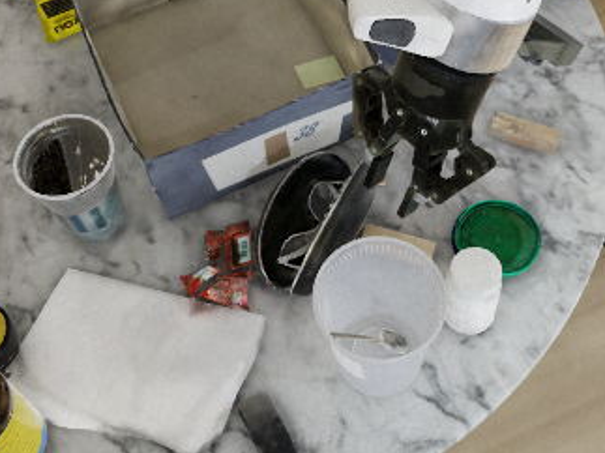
**Question:** Distance from camera: which is greater, the open shoe box at column 191, row 17 or the black case at column 285, row 212?
**Answer:** The open shoe box.

**Question:** Distance from camera: which is greater, the spot at column 429, row 212 or the spot at column 491, row 448?
**Answer:** The spot at column 491, row 448.

**Question:** Distance from camera: which is greater, the spot at column 427, row 34 or the spot at column 44, row 189?
**Answer:** The spot at column 44, row 189.

**Question:** Distance from camera: which is greater, the spot at column 341, row 12 or the clear plastic cup at column 416, row 304?
**Answer:** The spot at column 341, row 12.

**Question:** Range to the white napkin at column 77, row 367?
**Answer:** 927 mm.

**Question:** Work out how far the spot at column 102, row 208 is from the camera's viewpoint.
**Answer:** 941 mm.

**Question:** So how far is the clear plastic cup at column 416, row 304 from the open shoe box at column 191, row 17?
**Answer:** 494 mm.

**Question:** Report the point-to-point distance between the white napkin at column 77, row 367 and the black case at column 285, row 212.
**Answer:** 263 mm.

